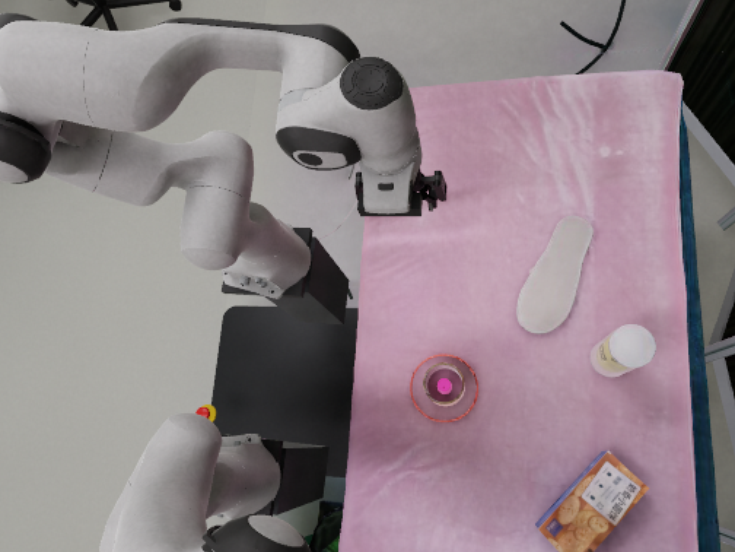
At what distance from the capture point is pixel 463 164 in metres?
1.26

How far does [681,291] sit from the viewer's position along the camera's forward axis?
1.07m

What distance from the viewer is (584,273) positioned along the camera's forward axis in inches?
44.20

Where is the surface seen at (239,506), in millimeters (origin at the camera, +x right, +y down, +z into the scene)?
(-248, 447, 988)

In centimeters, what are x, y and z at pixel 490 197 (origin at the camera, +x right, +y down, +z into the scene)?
(28.6, -18.0, 121.7)

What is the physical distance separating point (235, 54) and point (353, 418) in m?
0.75

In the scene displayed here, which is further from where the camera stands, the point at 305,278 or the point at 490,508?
the point at 305,278

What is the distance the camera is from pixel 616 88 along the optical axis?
1239 millimetres

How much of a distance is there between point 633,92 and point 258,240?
92.4 centimetres

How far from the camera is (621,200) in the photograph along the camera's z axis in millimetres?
1155

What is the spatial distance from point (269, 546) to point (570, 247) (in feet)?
2.94

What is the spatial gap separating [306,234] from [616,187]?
712mm

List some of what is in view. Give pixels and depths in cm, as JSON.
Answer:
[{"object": "insole", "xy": [566, 247], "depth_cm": 114.0}]

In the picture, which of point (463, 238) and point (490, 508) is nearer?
point (490, 508)

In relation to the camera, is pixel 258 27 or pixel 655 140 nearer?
pixel 258 27

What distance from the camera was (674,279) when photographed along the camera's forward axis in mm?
1083

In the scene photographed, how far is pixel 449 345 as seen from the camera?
44.55 inches

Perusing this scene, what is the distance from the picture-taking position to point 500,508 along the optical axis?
101.2cm
